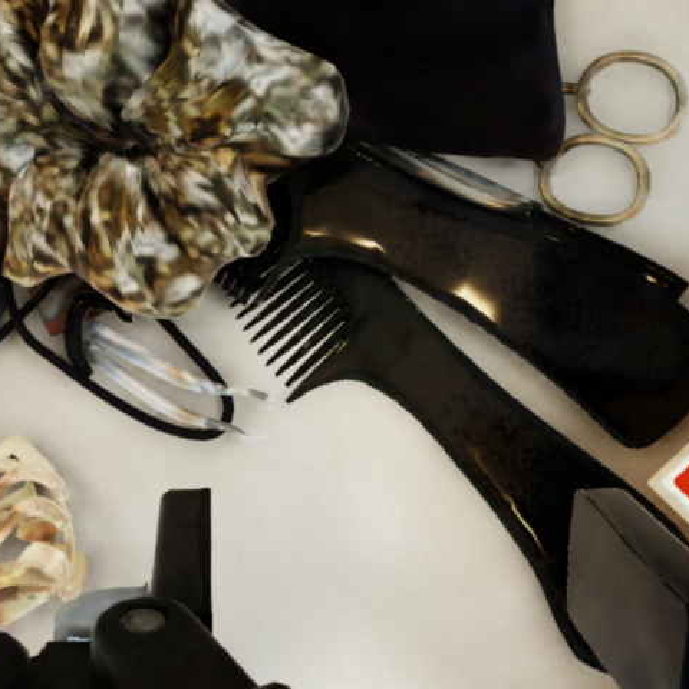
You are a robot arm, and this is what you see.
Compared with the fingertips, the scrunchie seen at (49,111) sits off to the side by 6.7 centimetres to the left.
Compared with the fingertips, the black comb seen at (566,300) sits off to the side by 6.4 centimetres to the right.
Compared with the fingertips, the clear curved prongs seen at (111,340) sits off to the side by 5.6 centimetres to the left.
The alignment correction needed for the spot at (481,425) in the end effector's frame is 4.4 centimetres to the right and 2.2 centimetres down.
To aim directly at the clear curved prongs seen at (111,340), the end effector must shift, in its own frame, down.
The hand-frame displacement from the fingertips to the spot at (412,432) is 2.8 centimetres to the right, 2.7 centimetres down and 11.7 centimetres forward.
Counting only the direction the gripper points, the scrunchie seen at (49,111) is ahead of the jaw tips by 12.8 centimetres.
